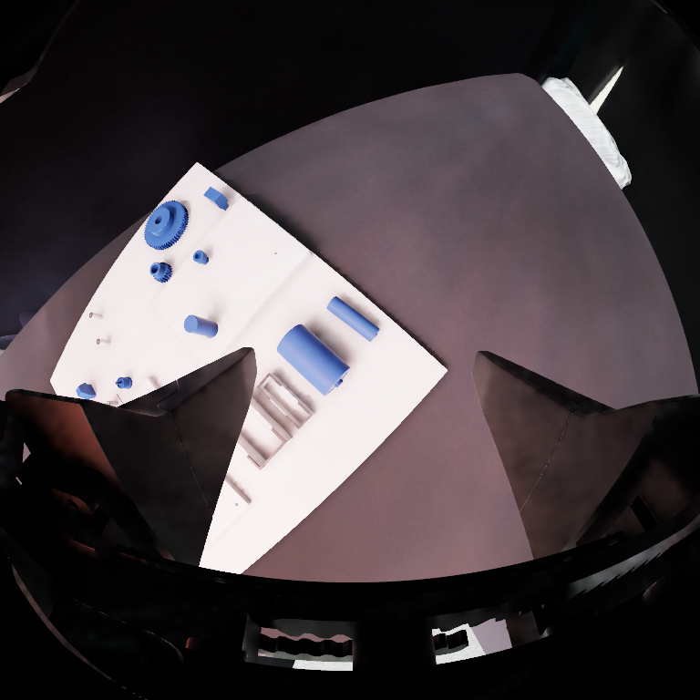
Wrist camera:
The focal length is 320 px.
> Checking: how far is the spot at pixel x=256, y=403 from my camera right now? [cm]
29.2 centimeters
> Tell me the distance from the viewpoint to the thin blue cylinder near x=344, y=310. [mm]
278 millimeters
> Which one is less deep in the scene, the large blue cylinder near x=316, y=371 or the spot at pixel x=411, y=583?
the spot at pixel x=411, y=583
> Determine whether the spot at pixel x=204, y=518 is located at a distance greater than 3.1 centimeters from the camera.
yes
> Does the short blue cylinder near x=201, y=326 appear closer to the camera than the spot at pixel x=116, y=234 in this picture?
yes
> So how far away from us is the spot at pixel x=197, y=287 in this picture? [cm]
29.8 centimeters
